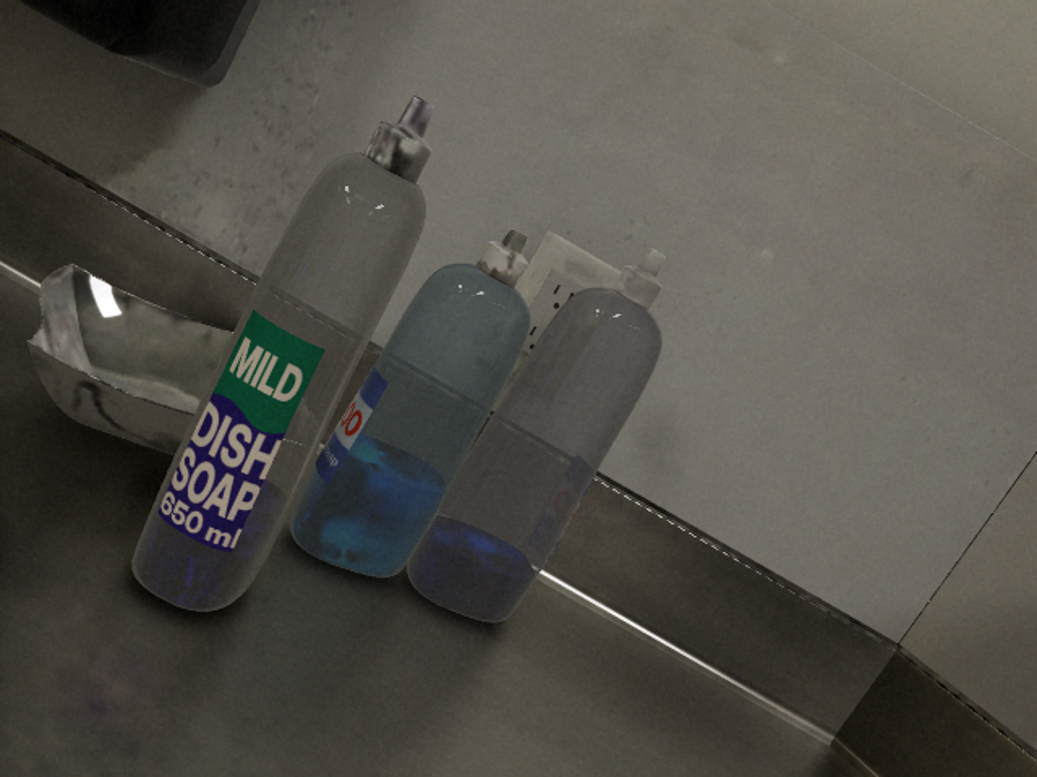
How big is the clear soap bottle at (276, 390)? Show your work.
Real span ≈ 23.1 cm
Edges: (174, 605), (382, 168)
Apparent span = √((382 - 174)² + (605 - 168)²) = 484 px
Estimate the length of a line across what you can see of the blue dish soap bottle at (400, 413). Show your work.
Real span ≈ 7.7 cm
Edges: (358, 391), (468, 450)
Apparent span = √((468 - 358)² + (450 - 391)²) = 125 px
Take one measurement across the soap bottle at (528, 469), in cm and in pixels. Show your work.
Real span ≈ 26.5 cm
Edges: (450, 610), (652, 249)
Apparent span = √((652 - 450)² + (610 - 249)²) = 414 px
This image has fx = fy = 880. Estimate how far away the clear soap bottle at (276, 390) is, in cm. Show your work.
Distance = focal length · real span / apparent span = 880 · 23.1 / 484 = 42.0 cm
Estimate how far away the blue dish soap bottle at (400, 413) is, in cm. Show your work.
Distance = focal length · real span / apparent span = 880 · 7.7 / 125 = 54.2 cm
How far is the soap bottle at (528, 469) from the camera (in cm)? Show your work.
Distance = focal length · real span / apparent span = 880 · 26.5 / 414 = 56.3 cm
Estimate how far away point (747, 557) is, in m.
0.713
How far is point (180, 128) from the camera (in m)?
0.684
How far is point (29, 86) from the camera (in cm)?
68.8
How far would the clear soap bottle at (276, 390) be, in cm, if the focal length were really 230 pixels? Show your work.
Distance = focal length · real span / apparent span = 230 · 23.1 / 484 = 11.0 cm
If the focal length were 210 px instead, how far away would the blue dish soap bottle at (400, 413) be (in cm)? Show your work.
Distance = focal length · real span / apparent span = 210 · 7.7 / 125 = 12.9 cm
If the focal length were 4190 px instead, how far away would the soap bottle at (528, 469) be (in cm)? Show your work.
Distance = focal length · real span / apparent span = 4190 · 26.5 / 414 = 268.2 cm
